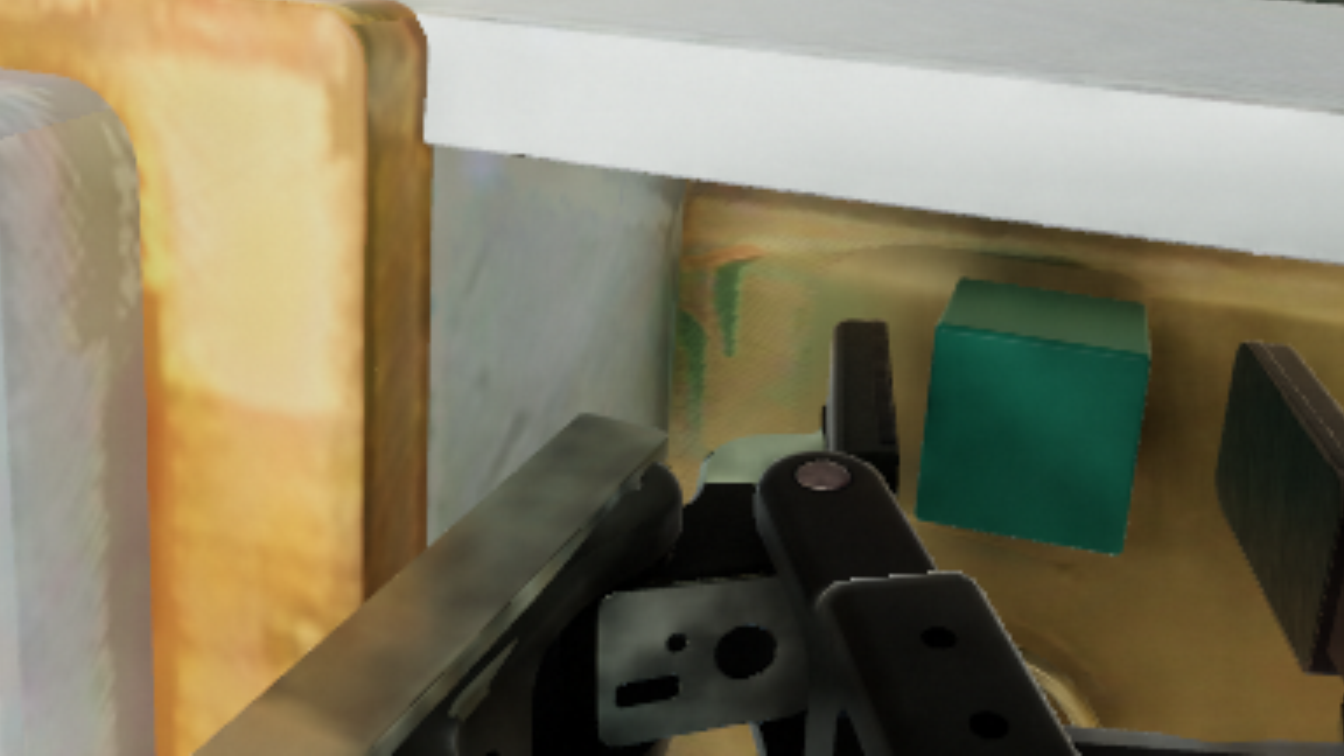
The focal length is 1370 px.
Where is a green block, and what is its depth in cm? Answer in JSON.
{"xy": [1044, 428], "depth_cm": 17.2}
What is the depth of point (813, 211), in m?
0.202
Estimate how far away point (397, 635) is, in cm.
9.3
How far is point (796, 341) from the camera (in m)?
0.206
